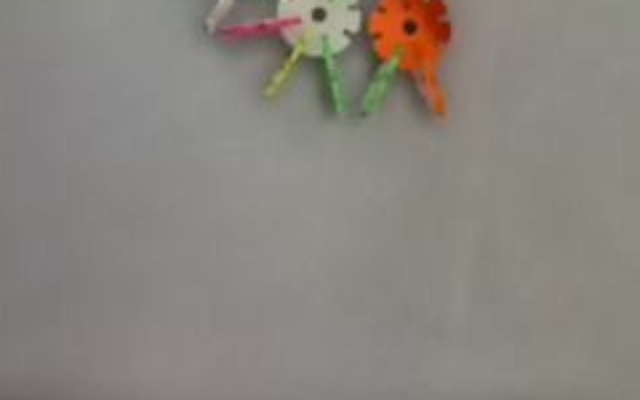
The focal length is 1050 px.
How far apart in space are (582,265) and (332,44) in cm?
13.9

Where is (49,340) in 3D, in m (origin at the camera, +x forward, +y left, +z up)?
(0.438, 0.110, -0.057)

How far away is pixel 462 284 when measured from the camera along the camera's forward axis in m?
0.434

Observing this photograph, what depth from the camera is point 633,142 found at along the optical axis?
425 millimetres

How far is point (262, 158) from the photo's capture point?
1.399 ft

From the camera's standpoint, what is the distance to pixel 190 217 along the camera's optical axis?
0.430m

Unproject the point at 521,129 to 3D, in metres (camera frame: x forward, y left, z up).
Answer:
(0.424, -0.082, 0.029)

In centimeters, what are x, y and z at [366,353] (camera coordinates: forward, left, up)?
(43.8, -2.0, -6.3)

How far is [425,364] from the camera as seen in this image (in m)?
0.439

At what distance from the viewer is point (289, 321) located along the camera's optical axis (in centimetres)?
43.6

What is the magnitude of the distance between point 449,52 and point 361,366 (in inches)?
5.31

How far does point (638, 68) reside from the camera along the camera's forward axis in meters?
0.420

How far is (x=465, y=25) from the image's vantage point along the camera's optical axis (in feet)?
1.372

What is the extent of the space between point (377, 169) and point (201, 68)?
0.082 metres

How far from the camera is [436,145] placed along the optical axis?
42.5cm
